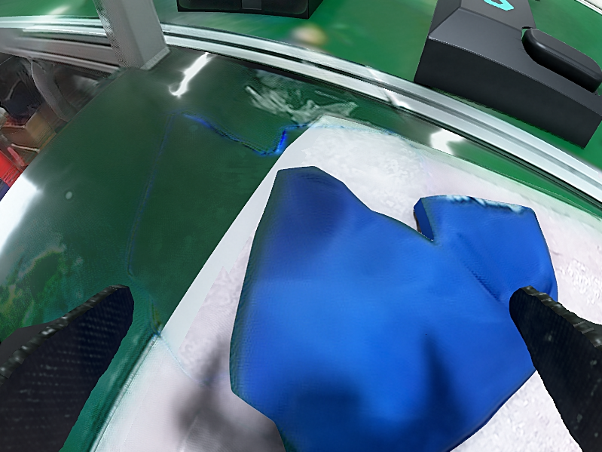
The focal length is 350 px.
Depth reading at the black plastic housing at pixel (536,81)? Around 24.7 cm.
Between the blue cloth at pixel (313,342) and the spot at (282,99), what's closest to the camera? The blue cloth at pixel (313,342).
depth check: the spot at (112,102) vs the spot at (196,294), which is farther The spot at (112,102).
How far away from the viewer does the spot at (572,101) sit? Around 24.1 cm.
Could you tell me how far apart the blue cloth at pixel (313,342) and the spot at (461,24) really are? Around 29.7 cm.
